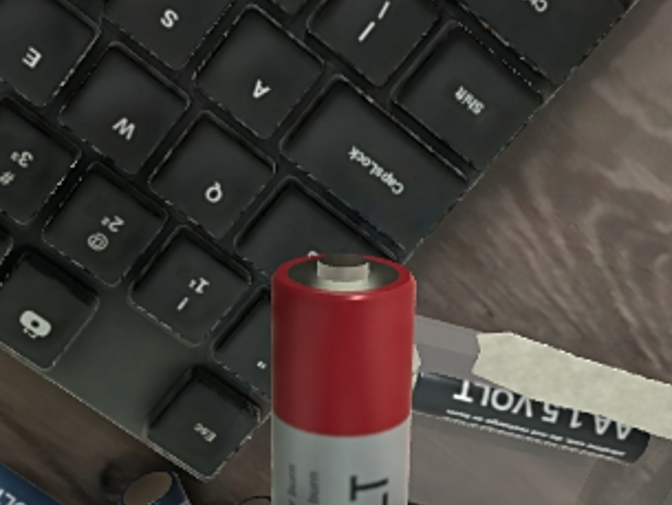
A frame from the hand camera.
Which is farther out, the surface at (393, 380) or the surface at (172, 375)? Answer in JSON. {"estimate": "surface at (172, 375)"}
closest to cam between the surface at (565, 446) and the surface at (465, 80)? Answer in JSON. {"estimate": "surface at (465, 80)"}
Give me the depth of the surface at (206, 106). (in millimetres) Answer in JSON. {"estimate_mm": 160}
